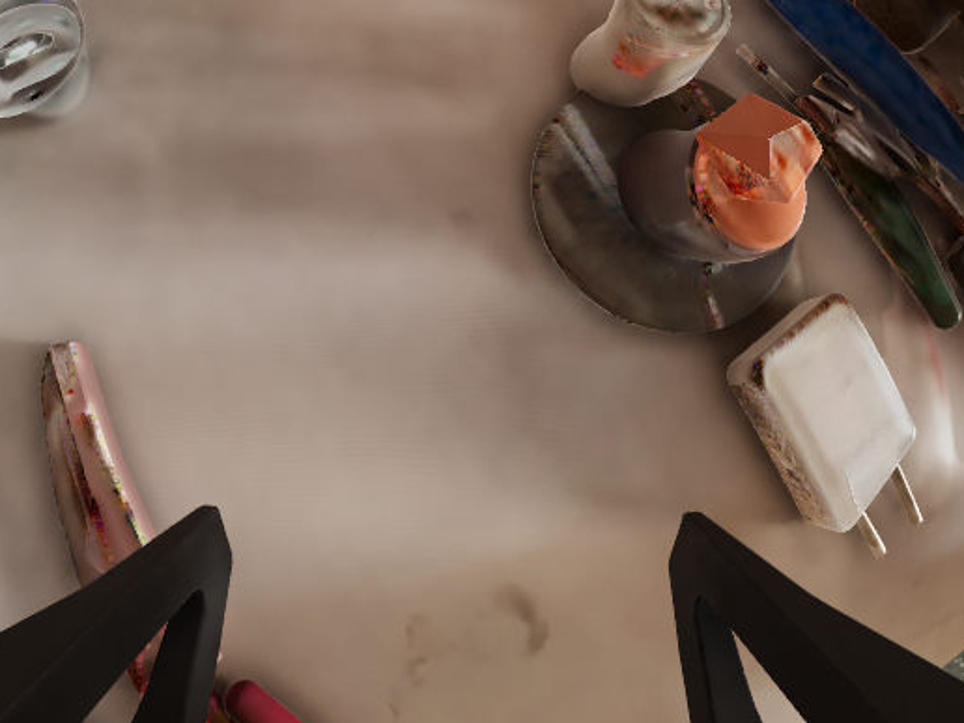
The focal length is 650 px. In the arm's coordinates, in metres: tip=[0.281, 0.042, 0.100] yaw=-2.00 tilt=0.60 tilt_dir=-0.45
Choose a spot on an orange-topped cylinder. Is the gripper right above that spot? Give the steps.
Orange-topped cylinder: pixel (720, 232)
Spot straight below the gripper: (450, 488)
Gap right in the image ≈ 0.063 m
Gap up in the image ≈ 0.065 m
Image right, in the arm's axes = (cos(yaw), sin(yaw)) = (cos(-2.00), sin(-2.00)) = (-0.416, -0.909)
Image up, in the arm's axes = (-sin(yaw), cos(yaw)) = (0.909, -0.416)
Move = gap right × image right + gap up × image up = 0.063 × (-0.416, -0.909) + 0.065 × (0.909, -0.416) = (0.033, -0.084) m
New position = tip + move = (0.281, 0.042) + (0.033, -0.084) = (0.314, -0.042) m
Distance to move = √(0.033² + (-0.084)²) = 0.090 m
Lined up (within 0.02 m)? 0.090 ≥ 0.02, so no
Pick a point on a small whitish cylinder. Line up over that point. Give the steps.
Small whitish cylinder: pixel (637, 66)
Spot straight below the gripper: (450, 488)
Gap right in the image ≈ 0.046 m
Gap up in the image ≈ 0.110 m
Image right, in the arm's axes = (cos(yaw), sin(yaw)) = (cos(-2.00), sin(-2.00)) = (-0.416, -0.909)
Image up, in the arm's axes = (-sin(yaw), cos(yaw)) = (0.909, -0.416)
Move = gap right × image right + gap up × image up = 0.046 × (-0.416, -0.909) + 0.110 × (0.909, -0.416) = (0.081, -0.088) m
New position = tip + move = (0.281, 0.042) + (0.081, -0.088) = (0.362, -0.046) m
Distance to move = √(0.081² + (-0.088)²) = 0.120 m
Lined up to begin with (within 0.02 m)? 0.120 ≥ 0.02, so no
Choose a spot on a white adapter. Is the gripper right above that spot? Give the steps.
White adapter: pixel (822, 376)
Spot straight below the gripper: (450, 488)
Gap right in the image ≈ 0.104 m
Gap up in the image ≈ 0.032 m
Image right, in the arm's axes = (cos(yaw), sin(yaw)) = (cos(-2.00), sin(-2.00)) = (-0.416, -0.909)
Image up, in the arm's axes = (-sin(yaw), cos(yaw)) = (0.909, -0.416)
Move = gap right × image right + gap up × image up = 0.104 × (-0.416, -0.909) + 0.032 × (0.909, -0.416) = (-0.014, -0.108) m
New position = tip + move = (0.281, 0.042) + (-0.014, -0.108) = (0.267, -0.066) m
Distance to move = √((-0.014)² + (-0.108)²) = 0.109 m
Lined up (within 0.02 m)? 0.109 ≥ 0.02, so no
